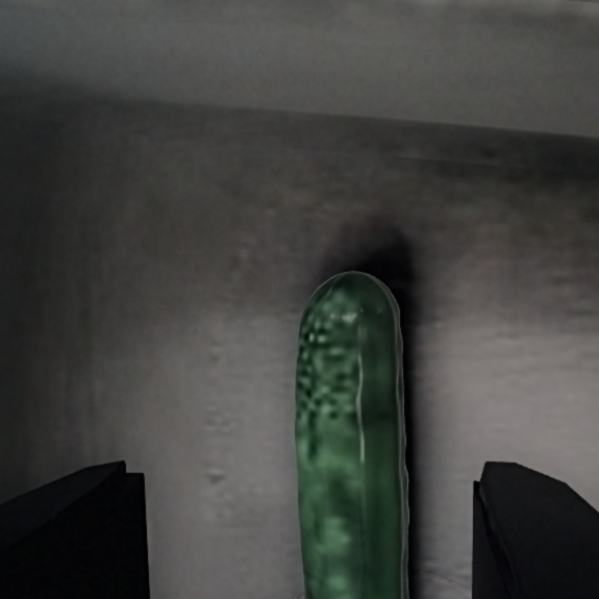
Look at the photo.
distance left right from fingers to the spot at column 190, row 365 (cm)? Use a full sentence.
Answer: The side offset from the fingertips to the spot at column 190, row 365 works out to 2.8 cm left.
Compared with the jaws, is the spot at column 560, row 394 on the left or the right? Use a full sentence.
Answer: Relative to the end effector, the spot at column 560, row 394 falls on the right.
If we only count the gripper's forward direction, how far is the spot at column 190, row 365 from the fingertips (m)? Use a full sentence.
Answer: Along the tool axis, the spot at column 190, row 365 sits beyond the tool tip by 0.042 m.
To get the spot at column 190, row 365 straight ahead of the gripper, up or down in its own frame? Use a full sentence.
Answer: For pointing at the spot at column 190, row 365, the required vertical shift in the gripper frame is up.
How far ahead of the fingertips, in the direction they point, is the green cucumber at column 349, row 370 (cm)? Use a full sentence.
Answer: Only counting the approach direction, the green cucumber at column 349, row 370 is forward of the fingertip plane by 2.3 cm.
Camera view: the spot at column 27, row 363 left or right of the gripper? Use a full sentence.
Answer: The lateral correction needed for the spot at column 27, row 363 is to the left.
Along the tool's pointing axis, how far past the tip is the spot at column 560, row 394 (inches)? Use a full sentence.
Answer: Depth-wise, along the approach, the spot at column 560, row 394 lies in front of the fingers by 1.6 in.
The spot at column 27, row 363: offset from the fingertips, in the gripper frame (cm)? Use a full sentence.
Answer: The hand-frame displacement from the fingertips to the spot at column 27, row 363 is 5.3 cm left, 2.0 cm up and 3.2 cm forward.
